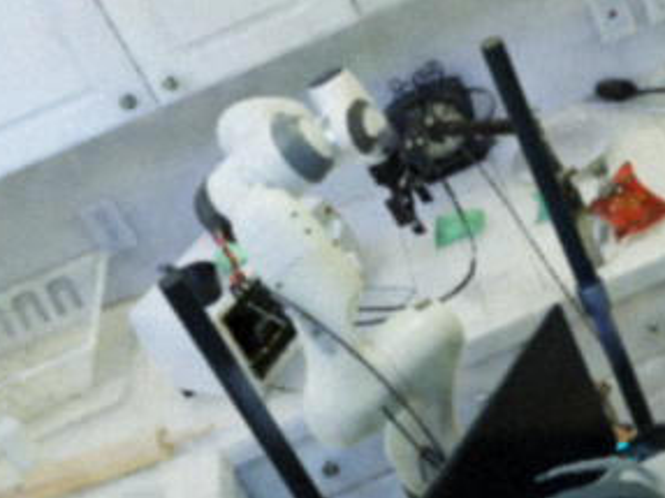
Find how much deeper the white dish rack at column 19, row 362 is than the surface at column 72, row 485 in this image. Reply in plain English.
I'd say 0.5 meters.
Depth reading at the surface at column 66, row 130? Reply in plain English.
Estimated at 2.4 meters.
Estimate the true distance between the white dish rack at column 19, row 362 and the surface at column 72, row 485. Reply in plain English.
It comes to 0.5 meters.
For this image, determine the depth of the surface at column 603, row 79. Reply in plain English.
Estimated at 2.7 meters.
Give me the range from the camera to the surface at column 631, row 96. Reply in plain English.
Roughly 2.7 meters from the viewpoint.
